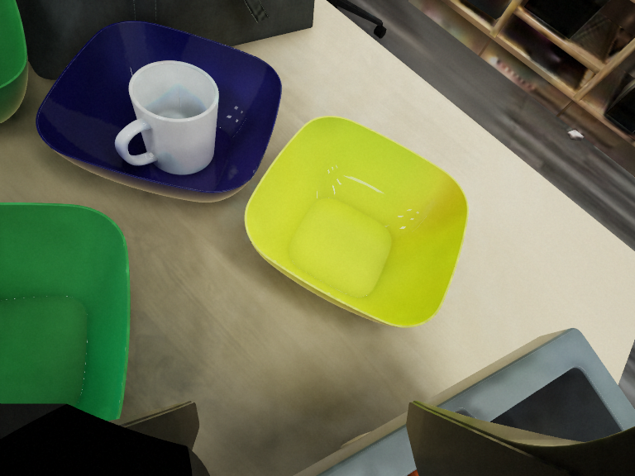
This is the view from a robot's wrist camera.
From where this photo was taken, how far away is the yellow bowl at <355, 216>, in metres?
0.448
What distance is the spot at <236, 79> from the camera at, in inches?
17.2
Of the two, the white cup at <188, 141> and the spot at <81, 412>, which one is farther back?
white cup at <188, 141>
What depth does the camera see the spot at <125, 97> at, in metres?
0.420
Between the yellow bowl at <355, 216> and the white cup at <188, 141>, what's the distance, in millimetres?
201
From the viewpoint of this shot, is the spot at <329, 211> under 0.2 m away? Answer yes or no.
No.
